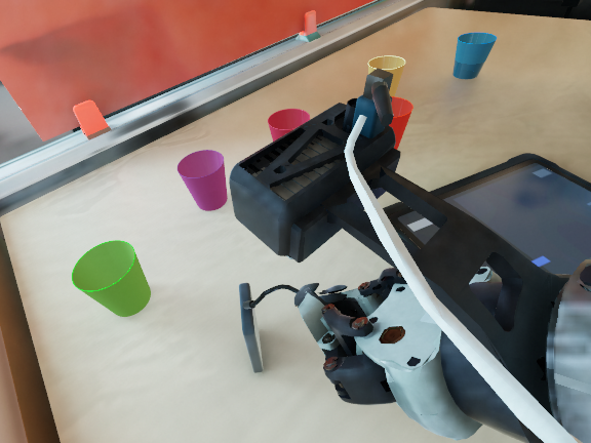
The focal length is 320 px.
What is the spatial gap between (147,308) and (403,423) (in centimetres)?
33.6

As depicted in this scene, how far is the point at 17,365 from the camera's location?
0.393 m

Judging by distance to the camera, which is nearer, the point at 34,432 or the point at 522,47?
the point at 34,432

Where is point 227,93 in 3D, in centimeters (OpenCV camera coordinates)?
(-18.9, -34.9, 85.1)

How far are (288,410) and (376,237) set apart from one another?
30.0 centimetres

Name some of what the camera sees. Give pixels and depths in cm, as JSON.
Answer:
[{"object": "purple plastic cup", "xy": [212, 188], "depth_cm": 51.3}, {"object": "dark power bank", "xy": [245, 322], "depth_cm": 28.6}, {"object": "green plastic cup", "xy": [113, 287], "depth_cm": 35.5}, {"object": "blue plastic cup", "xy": [474, 61], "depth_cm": 79.8}]

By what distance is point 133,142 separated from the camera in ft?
2.377

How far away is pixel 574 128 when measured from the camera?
25.92 inches

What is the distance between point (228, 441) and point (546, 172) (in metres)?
0.599

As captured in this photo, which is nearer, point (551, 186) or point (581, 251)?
point (581, 251)

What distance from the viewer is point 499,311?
0.107 metres

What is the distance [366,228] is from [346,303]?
130mm

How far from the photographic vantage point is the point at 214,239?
507 millimetres

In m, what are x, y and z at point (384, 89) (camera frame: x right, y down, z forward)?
(0.029, -0.044, 0.111)

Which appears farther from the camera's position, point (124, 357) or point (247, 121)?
point (247, 121)

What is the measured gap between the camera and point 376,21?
114.3 centimetres

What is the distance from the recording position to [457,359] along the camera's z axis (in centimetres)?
12.5

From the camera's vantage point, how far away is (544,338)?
0.109m
